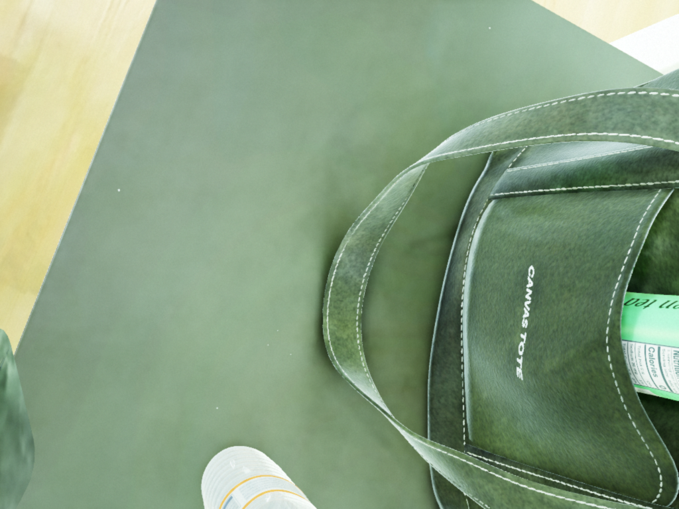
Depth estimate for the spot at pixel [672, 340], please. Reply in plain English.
In this image, the depth of the spot at pixel [672, 340] is roughly 39 cm.

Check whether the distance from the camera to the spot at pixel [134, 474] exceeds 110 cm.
no

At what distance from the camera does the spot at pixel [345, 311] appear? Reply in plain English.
The camera is separated from the spot at pixel [345, 311] by 59 cm.

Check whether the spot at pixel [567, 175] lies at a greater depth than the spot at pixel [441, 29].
no

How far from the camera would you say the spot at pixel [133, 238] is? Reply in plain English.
Seen from the camera, the spot at pixel [133, 238] lies at a depth of 54 cm.

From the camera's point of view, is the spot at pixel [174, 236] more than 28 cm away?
yes

